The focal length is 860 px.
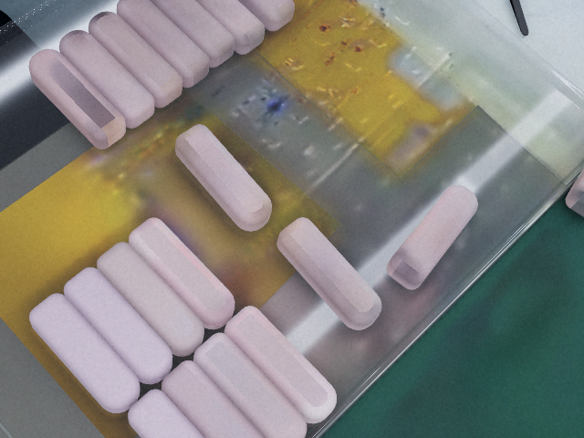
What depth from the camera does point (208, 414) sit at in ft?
1.916

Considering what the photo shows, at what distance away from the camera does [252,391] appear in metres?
0.595

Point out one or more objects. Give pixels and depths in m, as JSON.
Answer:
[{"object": "pink case", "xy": [342, 281], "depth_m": 0.640}]

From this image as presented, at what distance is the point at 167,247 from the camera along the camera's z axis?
0.631m

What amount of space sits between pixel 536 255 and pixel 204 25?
1.103ft

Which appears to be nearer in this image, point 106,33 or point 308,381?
point 308,381

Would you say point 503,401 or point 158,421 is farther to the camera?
point 503,401

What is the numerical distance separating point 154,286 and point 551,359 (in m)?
0.316

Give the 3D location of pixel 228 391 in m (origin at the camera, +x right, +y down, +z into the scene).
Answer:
(-0.044, 0.119, 0.594)

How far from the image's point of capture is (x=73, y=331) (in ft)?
1.949

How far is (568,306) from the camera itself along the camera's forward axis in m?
0.703

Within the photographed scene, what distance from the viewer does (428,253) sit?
66.0cm

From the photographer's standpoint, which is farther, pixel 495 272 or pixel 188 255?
pixel 495 272

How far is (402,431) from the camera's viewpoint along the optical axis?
0.640 m

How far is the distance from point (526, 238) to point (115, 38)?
1.241ft

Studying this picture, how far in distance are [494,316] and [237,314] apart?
21.2 centimetres

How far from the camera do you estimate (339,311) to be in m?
0.640

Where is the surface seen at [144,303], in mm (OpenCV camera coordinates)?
(-105, 60, 610)
